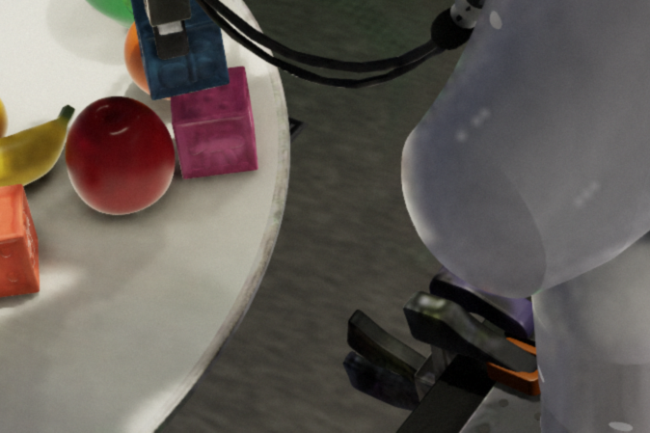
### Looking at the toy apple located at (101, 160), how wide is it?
About 0.07m.

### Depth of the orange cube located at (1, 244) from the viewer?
About 1.44m.

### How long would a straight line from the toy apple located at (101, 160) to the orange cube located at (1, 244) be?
About 0.09m.

